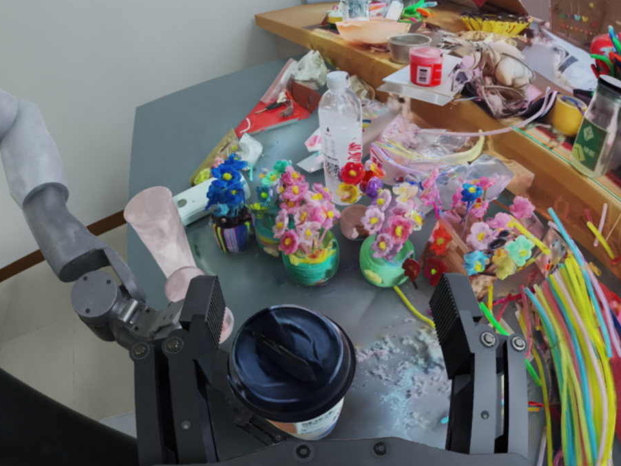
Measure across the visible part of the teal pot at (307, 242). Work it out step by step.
Actual size ≈ 13.7 cm
Opposite edges: (304, 284), (307, 182)
Size in the image = √((307 − 304)² + (284 − 182)²) = 102 px
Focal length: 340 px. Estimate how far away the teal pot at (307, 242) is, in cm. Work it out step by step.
Distance = focal length × actual size / size in the image = 340 × 13.7 / 102 = 45.7 cm
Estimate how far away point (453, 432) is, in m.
0.08
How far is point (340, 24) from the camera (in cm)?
73.3
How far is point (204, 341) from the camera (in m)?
0.09
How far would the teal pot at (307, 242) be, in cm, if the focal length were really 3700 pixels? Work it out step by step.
Distance = focal length × actual size / size in the image = 3700 × 13.7 / 102 = 497.0 cm
